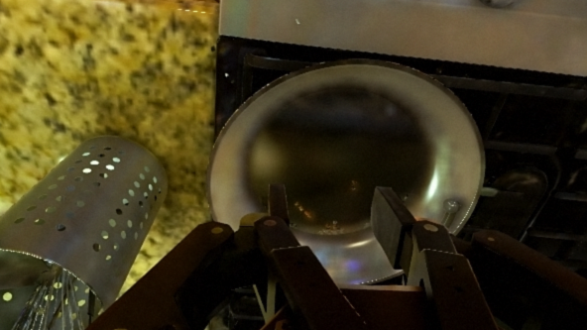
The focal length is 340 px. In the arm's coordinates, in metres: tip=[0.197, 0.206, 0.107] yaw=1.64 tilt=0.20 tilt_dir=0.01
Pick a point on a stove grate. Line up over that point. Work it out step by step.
Stove grate: pixel (573, 238)
Where the gripper would land: (304, 88)
Error right in the picture ≈ 0.349 m
Error up in the picture ≈ -0.179 m
Picture right, in the arm's axes = (cos(yaw), sin(yaw)) = (cos(1.64), sin(1.64)) = (-0.069, 0.998)
Picture up, in the arm's axes = (-sin(yaw), cos(yaw)) = (-0.998, -0.069)
Move = error right × picture right + error up × picture up = 0.349 × (-0.069, 0.998) + (-0.179) × (-0.998, -0.069) = (0.155, 0.361) m
Goal = tip + move = (0.197, 0.206) + (0.155, 0.361) = (0.352, 0.567) m
Length of the move = √(0.155² + 0.361²) = 0.393 m
Lined up before moving (within 0.02 m)? 0.393 ≥ 0.02, so no
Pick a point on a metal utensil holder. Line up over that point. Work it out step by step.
Metal utensil holder: pixel (123, 162)
Where the gripper would land: (304, 88)
Error right in the picture ≈ -0.185 m
Error up in the picture ≈ -0.082 m
Picture right, in the arm's axes = (cos(yaw), sin(yaw)) = (cos(1.64), sin(1.64)) = (-0.069, 0.998)
Picture up, in the arm's axes = (-sin(yaw), cos(yaw)) = (-0.998, -0.069)
Move = error right × picture right + error up × picture up = -0.185 × (-0.069, 0.998) + (-0.082) × (-0.998, -0.069) = (0.095, -0.179) m
Goal = tip + move = (0.197, 0.206) + (0.095, -0.179) = (0.292, 0.027) m
Length of the move = √(0.095² + (-0.179)²) = 0.203 m
Lined up before moving (within 0.02 m)? 0.203 ≥ 0.02, so no
